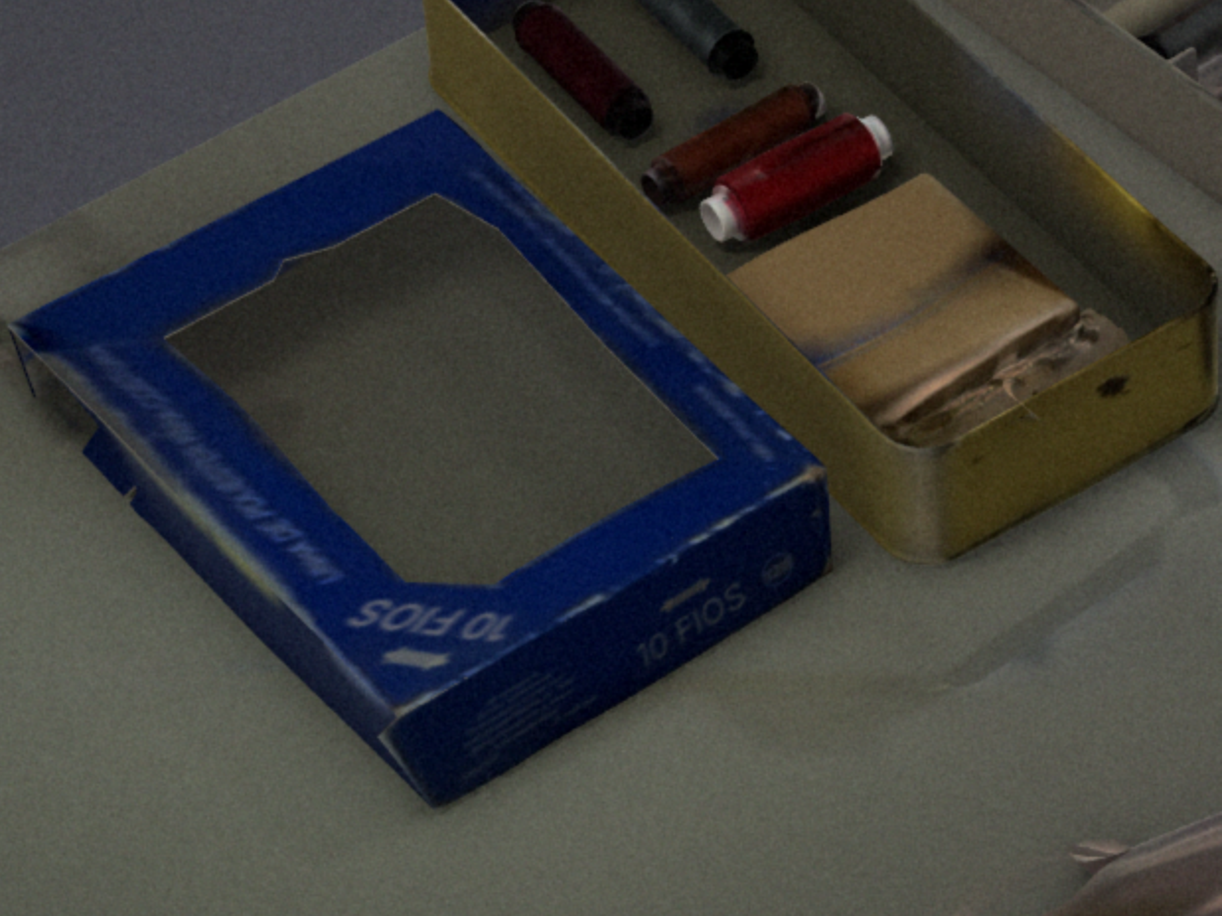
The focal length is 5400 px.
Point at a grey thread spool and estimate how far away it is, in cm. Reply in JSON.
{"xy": [711, 42], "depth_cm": 159.3}
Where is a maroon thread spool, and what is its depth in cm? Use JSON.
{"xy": [571, 44], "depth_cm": 159.4}
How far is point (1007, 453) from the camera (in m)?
1.440
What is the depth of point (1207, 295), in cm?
147.1
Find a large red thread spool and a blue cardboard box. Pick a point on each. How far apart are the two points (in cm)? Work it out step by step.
Large red thread spool: at (743, 190), depth ≈ 153.6 cm
Blue cardboard box: at (589, 484), depth ≈ 143.6 cm
Difference across the image ≈ 9.2 cm
Depth difference = 153.6 - 143.6 = 10.0 cm
Total distance = √(difference across the image² + depth difference²) = √(9.2² + 10.0²) = 13.6 cm
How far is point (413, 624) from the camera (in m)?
1.406
